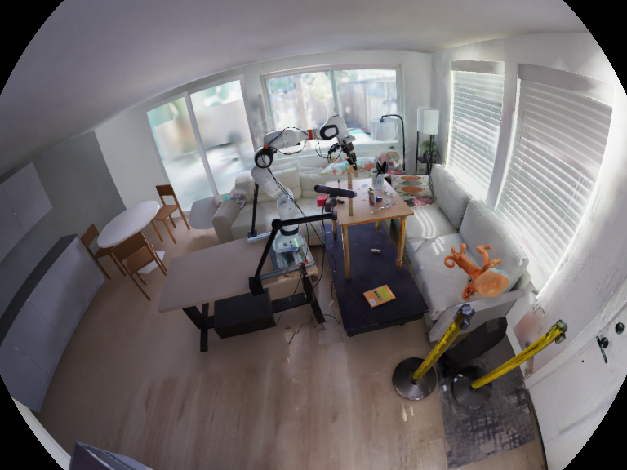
- direct distance the yellow post at (x=479, y=390)–point (x=399, y=193): 2.17 meters.
- farther from viewpoint the yellow post at (x=479, y=390) vs the patterned cushion at (x=408, y=183): The patterned cushion.
- point (x=389, y=308) depth: 1.51 meters.
